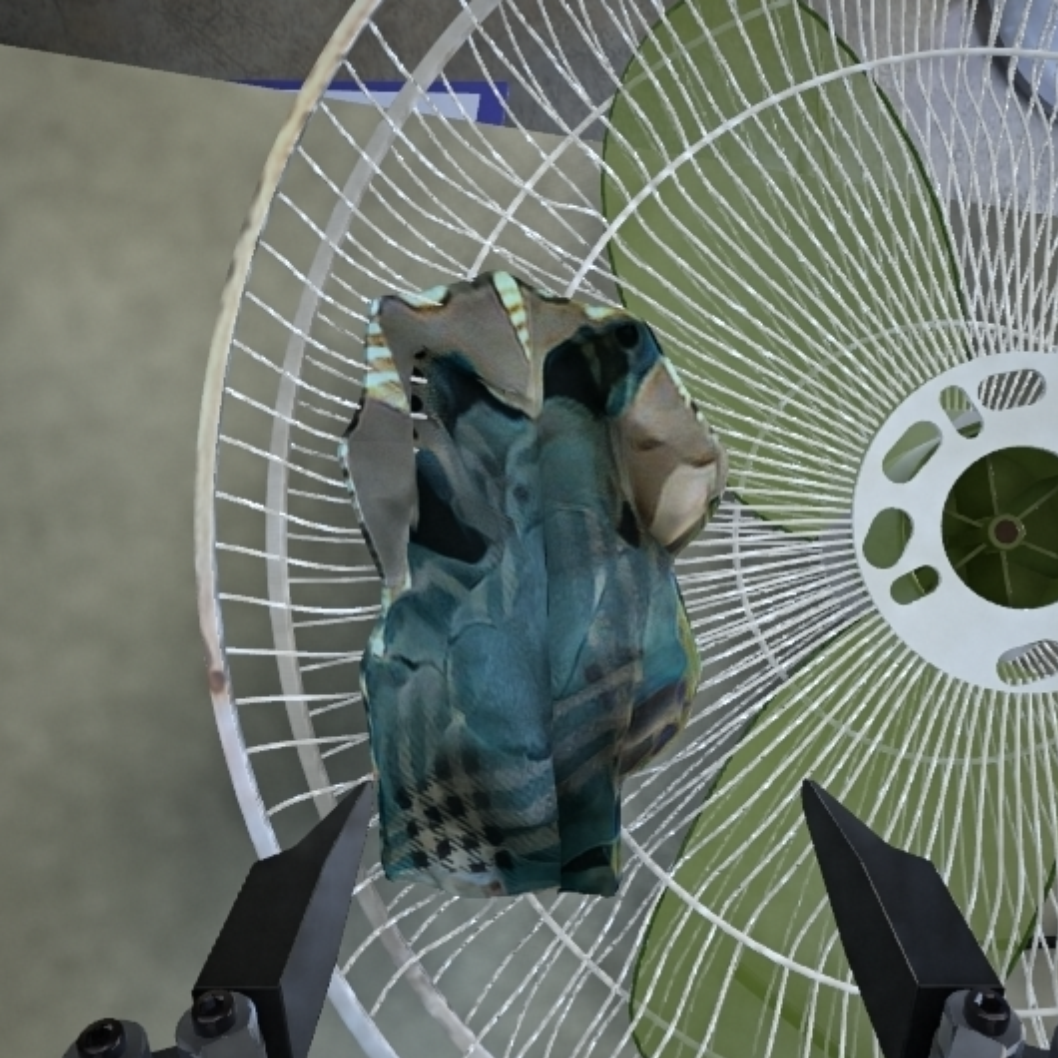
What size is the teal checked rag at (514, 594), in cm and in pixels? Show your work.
Actual size: about 16.6 cm
Edge pixels: (474, 898), (555, 295)
Apparent size = sqrt((555 - 474)^2 + (898 - 295)^2) = 608 px
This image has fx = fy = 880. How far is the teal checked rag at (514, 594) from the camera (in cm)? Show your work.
Distance from the camera = focal length * actual size / apparent size = 880 * 16.6 / 608 = 24.0 cm
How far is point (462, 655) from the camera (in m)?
0.227
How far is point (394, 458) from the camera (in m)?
0.237
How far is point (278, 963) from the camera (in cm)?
12.6
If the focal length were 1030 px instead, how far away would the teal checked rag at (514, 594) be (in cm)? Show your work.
Distance from the camera = focal length * actual size / apparent size = 1030 * 16.6 / 608 = 28.1 cm
